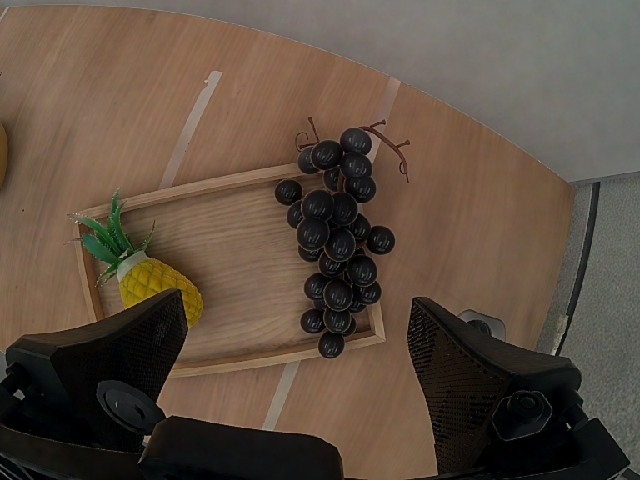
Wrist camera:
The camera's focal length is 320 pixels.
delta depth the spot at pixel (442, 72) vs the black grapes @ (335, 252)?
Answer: around 43 millimetres
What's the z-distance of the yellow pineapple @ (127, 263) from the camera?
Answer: around 207 millimetres
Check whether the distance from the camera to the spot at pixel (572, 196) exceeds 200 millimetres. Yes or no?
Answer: yes
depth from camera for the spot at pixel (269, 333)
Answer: around 258 millimetres
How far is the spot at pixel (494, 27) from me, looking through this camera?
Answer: around 157 millimetres
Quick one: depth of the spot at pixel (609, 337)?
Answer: around 204 millimetres
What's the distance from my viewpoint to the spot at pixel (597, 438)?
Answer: around 44 millimetres
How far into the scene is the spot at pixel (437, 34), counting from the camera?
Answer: around 192 millimetres
